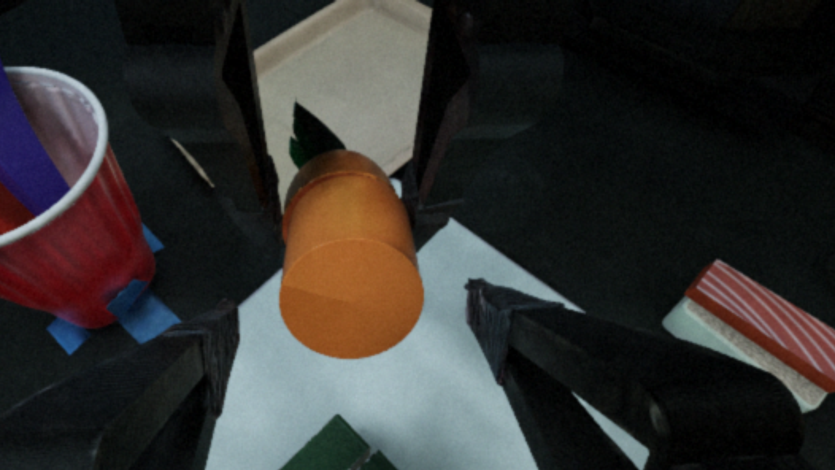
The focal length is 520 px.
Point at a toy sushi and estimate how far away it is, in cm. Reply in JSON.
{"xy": [726, 299], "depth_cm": 25.9}
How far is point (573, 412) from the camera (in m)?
0.117
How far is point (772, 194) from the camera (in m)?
0.331
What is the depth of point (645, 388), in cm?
7.6
